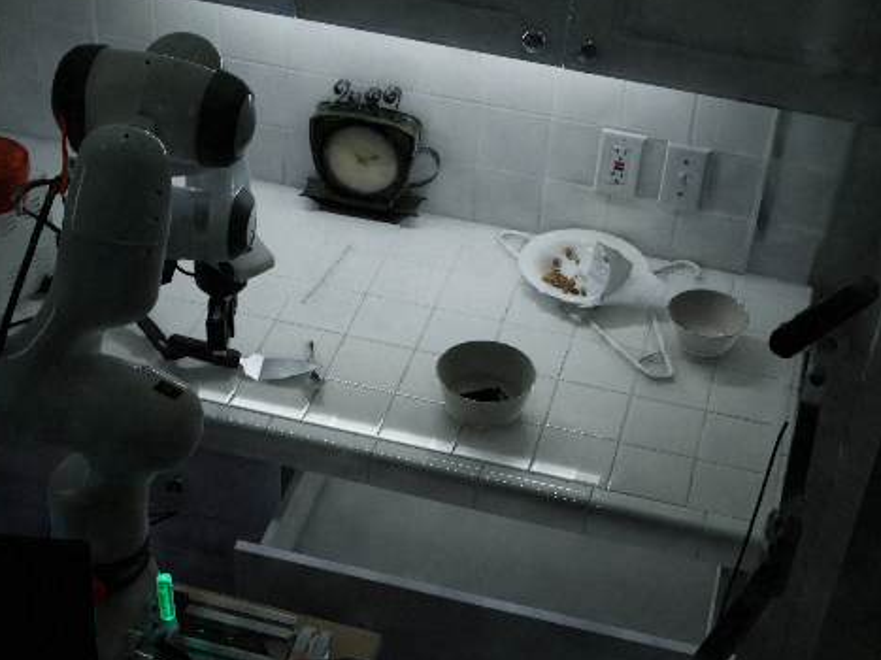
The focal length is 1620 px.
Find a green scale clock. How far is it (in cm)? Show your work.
Position in the image: (383, 159)
Edge pixels: (309, 142), (441, 161)
Size in the image = sqrt((441 - 309)**2 + (161 - 142)**2) = 133 px
Actual size ~ 22.1 cm
Distance = focal length * actual size / size in the image = 1620 * 22.1 / 133 = 269.2 cm
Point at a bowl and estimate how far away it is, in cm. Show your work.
Position in the image: (457, 366)
Edge pixels: (437, 383), (535, 383)
Size in the image = 535 - 437 = 98 px
Actual size ~ 14.5 cm
Distance = focal length * actual size / size in the image = 1620 * 14.5 / 98 = 239.7 cm
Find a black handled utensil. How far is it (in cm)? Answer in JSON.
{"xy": [249, 366], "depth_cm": 237.5}
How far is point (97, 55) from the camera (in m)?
1.696
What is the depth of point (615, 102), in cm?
251.3
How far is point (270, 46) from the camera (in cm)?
261.2
